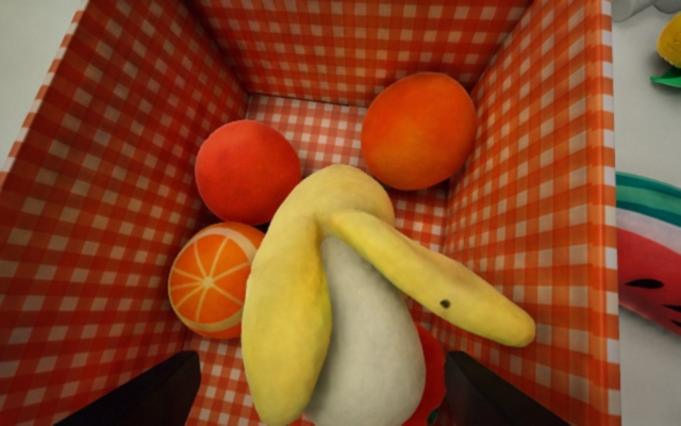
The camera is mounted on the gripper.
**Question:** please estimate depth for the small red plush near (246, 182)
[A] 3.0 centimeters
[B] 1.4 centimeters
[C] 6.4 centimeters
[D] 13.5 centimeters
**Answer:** D

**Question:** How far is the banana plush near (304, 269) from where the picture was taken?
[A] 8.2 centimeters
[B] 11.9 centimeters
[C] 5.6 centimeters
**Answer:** A

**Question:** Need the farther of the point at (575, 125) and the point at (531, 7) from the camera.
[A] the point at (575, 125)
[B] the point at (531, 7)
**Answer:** B

